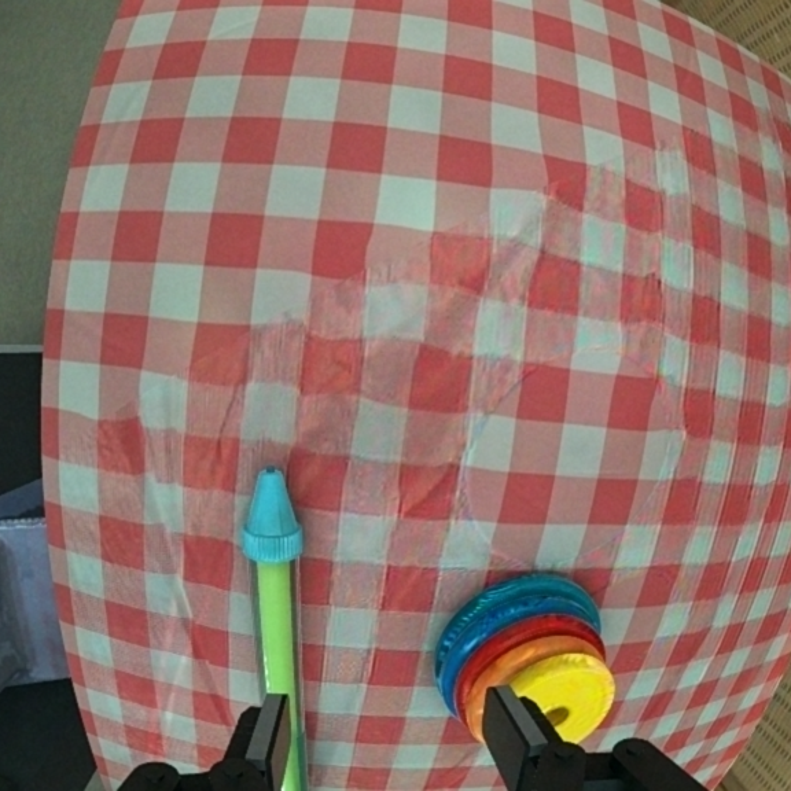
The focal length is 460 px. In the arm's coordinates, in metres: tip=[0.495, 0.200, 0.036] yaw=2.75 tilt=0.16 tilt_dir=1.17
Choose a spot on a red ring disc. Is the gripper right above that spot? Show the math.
Red ring disc: at (507, 637)
Where the gripper would land: (370, 553)
Error right in the picture: about 0.075 m
Error up in the picture: about -0.037 m
Picture right, in the arm's axes = (cos(yaw), sin(yaw)) = (cos(2.75), sin(2.75)) = (-0.924, 0.382)
Picture up, in the arm's axes = (-sin(yaw), cos(yaw)) = (-0.382, -0.924)
Move = error right * picture right + error up * picture up = 0.075 * (-0.924, 0.382) + (-0.037) * (-0.382, -0.924) = (-0.055, 0.063) m
Target = tip + move = (0.495, 0.200) + (-0.055, 0.063) = (0.440, 0.263) m
Distance to move = sqrt((-0.055)^2 + 0.063^2) = 0.084 m
Lined up (within 0.02 m)? 0.084 >= 0.02, so no
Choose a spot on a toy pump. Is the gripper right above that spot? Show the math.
Toy pump: at (275, 633)
Where the gripper would land: (370, 553)
Error right in the picture: about -0.054 m
Error up in the picture: about -0.037 m
Picture right, in the arm's axes = (cos(yaw), sin(yaw)) = (cos(2.75), sin(2.75)) = (-0.924, 0.382)
Picture up, in the arm's axes = (-sin(yaw), cos(yaw)) = (-0.382, -0.924)
Move = error right * picture right + error up * picture up = -0.054 * (-0.924, 0.382) + (-0.037) * (-0.382, -0.924) = (0.064, 0.014) m
Target = tip + move = (0.495, 0.200) + (0.064, 0.014) = (0.559, 0.214) m
Distance to move = sqrt(0.064^2 + 0.014^2) = 0.066 m
Lined up (within 0.02 m)? 0.066 >= 0.02, so no
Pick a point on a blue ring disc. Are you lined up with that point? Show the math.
Blue ring disc: at (565, 606)
Where the gripper would land: (370, 553)
Error right in the picture: about 0.115 m
Error up in the picture: about -0.029 m
Picture right, in the arm's axes = (cos(yaw), sin(yaw)) = (cos(2.75), sin(2.75)) = (-0.924, 0.382)
Picture up, in the arm's axes = (-sin(yaw), cos(yaw)) = (-0.382, -0.924)
Move = error right * picture right + error up * picture up = 0.115 * (-0.924, 0.382) + (-0.029) * (-0.382, -0.924) = (-0.095, 0.071) m
Target = tip + move = (0.495, 0.200) + (-0.095, 0.071) = (0.400, 0.271) m
Distance to move = sqrt((-0.095)^2 + 0.071^2) = 0.119 m
Lined up (within 0.02 m)? 0.119 >= 0.02, so no
